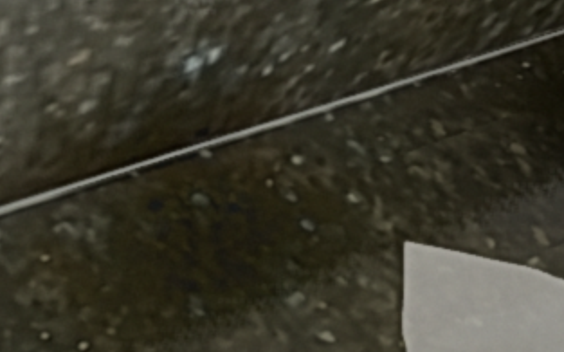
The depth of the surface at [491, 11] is 585 millimeters.
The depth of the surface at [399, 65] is 569 millimeters.
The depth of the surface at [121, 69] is 424 millimeters.
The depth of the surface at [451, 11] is 558 millimeters.
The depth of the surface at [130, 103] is 445 millimeters.
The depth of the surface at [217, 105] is 488 millimeters.
